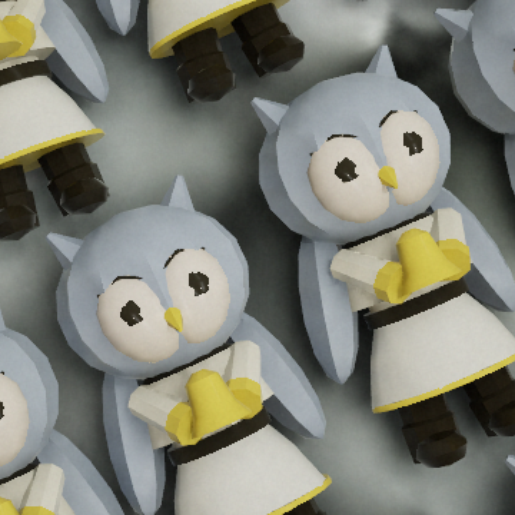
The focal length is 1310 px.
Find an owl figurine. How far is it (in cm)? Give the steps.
Position in the image: (211, 82)
Edge pixels: (148, 52), (304, 52)
Span in the image = 304 - 148 = 156 px
Real span ~ 2.4 cm
Distance from the camera = focal length * real span / span in the image = 1310 * 2.4 / 156 = 20.2 cm
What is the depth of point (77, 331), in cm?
19.2
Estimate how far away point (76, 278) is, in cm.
19.2
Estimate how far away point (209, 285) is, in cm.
18.6
